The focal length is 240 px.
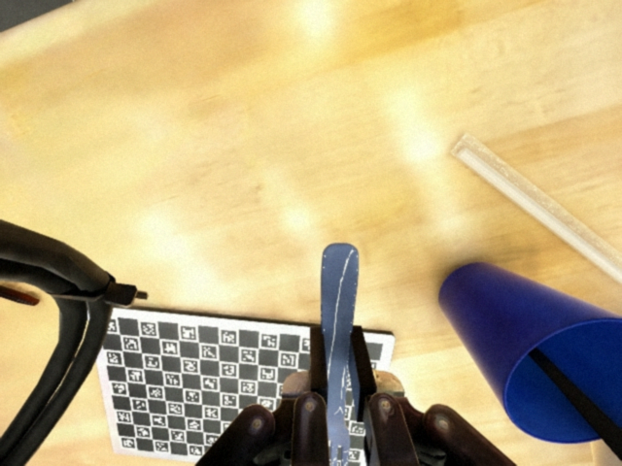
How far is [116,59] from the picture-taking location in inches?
7.07

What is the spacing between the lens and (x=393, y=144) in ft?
0.613

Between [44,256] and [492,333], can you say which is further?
[492,333]

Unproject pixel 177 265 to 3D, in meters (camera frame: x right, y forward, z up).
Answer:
(-0.125, 0.223, -0.031)

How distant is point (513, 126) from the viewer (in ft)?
0.591

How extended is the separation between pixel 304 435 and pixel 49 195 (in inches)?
11.16

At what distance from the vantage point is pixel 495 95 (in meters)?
0.175

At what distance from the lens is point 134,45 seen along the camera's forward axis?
6.95 inches

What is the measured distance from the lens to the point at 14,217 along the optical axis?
0.217 m

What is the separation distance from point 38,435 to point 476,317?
0.209 metres

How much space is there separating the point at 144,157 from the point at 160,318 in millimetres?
150

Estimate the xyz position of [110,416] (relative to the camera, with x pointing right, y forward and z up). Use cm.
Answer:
(-22.6, 26.7, -20.8)

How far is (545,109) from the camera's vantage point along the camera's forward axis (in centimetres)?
17.6

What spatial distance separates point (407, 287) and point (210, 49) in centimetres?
25.1

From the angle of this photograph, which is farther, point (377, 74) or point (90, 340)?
point (377, 74)

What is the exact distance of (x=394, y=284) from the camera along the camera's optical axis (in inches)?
8.59

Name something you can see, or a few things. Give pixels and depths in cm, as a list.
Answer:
- black utensil (588, 410): 13.8 cm
- clear plastic strip (560, 221): 19.0 cm
